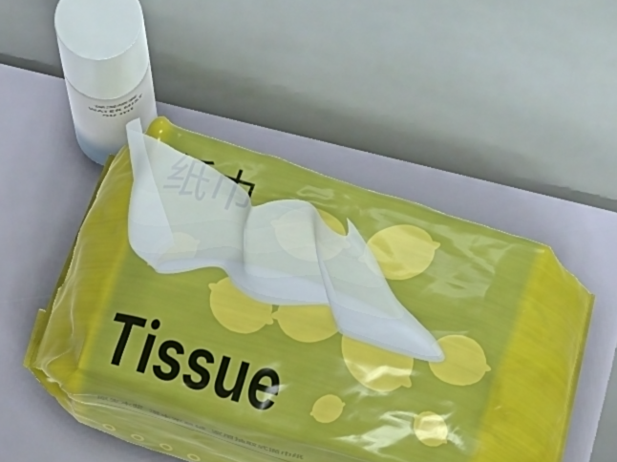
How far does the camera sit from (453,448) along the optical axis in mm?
1358

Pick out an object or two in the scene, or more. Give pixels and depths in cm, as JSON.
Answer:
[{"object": "tissue", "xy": [212, 204], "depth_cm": 130.9}]

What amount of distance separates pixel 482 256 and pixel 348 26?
9.7cm

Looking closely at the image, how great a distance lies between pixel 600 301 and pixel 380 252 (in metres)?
0.113

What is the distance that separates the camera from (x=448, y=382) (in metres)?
1.355

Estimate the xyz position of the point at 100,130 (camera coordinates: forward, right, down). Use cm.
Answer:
(142.1, -7.8, -3.8)

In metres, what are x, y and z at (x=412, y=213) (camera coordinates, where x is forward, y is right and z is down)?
(1.380, 0.038, -0.006)

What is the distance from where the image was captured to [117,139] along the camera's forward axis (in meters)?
1.430

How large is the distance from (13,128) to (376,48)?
0.553 feet

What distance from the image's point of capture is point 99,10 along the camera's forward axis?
135.4 centimetres

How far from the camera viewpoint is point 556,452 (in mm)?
1387

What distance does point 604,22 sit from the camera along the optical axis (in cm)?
129.5

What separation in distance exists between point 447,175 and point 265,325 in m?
0.135

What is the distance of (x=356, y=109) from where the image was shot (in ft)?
4.733

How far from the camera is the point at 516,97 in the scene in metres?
1.387
